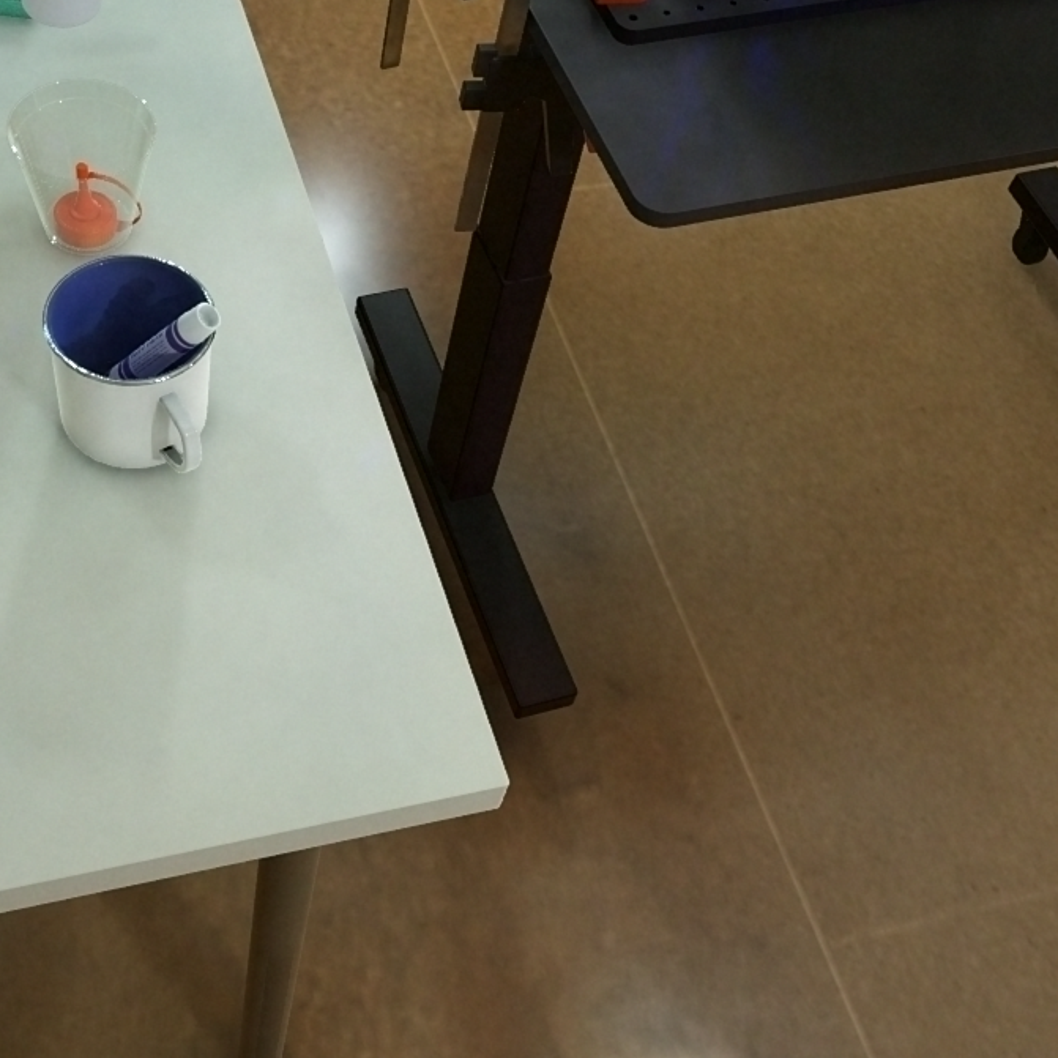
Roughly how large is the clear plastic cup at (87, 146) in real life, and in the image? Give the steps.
Physical size ≈ 10.6 cm
Edge pixels: (60, 80), (127, 239)
Size in pixels = √((127 - 60)² + (239 - 80)²) = 173 px
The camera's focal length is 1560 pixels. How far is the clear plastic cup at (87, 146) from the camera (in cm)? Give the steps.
Depth = focal length · physical size / size in pixels = 1560 · 10.6 / 173 = 95.6 cm
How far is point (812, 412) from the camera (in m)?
1.94
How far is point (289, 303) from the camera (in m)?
1.01
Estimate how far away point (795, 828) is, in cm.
163.8
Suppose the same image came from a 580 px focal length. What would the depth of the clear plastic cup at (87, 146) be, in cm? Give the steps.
Depth = focal length · physical size / size in pixels = 580 · 10.6 / 173 = 35.5 cm
